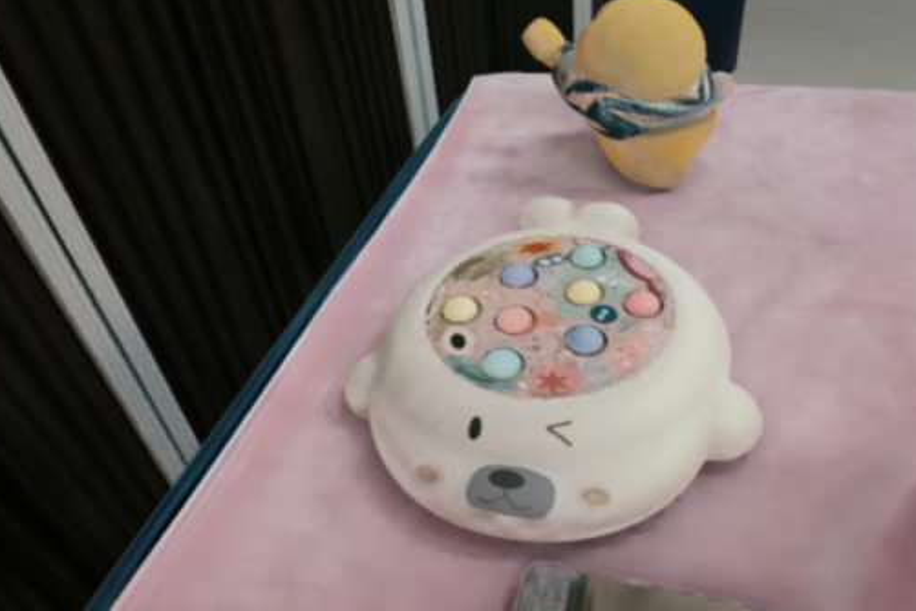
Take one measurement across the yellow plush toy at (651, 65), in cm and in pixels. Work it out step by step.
True size ≈ 11.7 cm
Opposite edges: (583, 118), (699, 29)
Apparent size = √((699 − 583)² + (118 − 29)²) = 146 px
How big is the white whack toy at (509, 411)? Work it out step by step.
True size ≈ 20.3 cm
Opposite edges: (400, 484), (699, 285)
Apparent size = √((699 − 400)² + (484 − 285)²) = 359 px
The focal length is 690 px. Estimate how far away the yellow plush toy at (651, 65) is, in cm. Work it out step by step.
Distance = focal length × true size ÷ apparent size = 690 × 11.7 ÷ 146 = 55.3 cm
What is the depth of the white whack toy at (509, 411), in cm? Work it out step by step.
Distance = focal length × true size ÷ apparent size = 690 × 20.3 ÷ 359 = 39.0 cm
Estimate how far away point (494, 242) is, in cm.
45.4
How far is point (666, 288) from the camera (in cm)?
41.2
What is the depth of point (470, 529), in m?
0.333
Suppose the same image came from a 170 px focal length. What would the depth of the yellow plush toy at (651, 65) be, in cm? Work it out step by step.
Distance = focal length × true size ÷ apparent size = 170 × 11.7 ÷ 146 = 13.6 cm
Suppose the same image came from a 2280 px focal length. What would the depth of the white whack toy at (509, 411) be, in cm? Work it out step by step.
Distance = focal length × true size ÷ apparent size = 2280 × 20.3 ÷ 359 = 128.9 cm
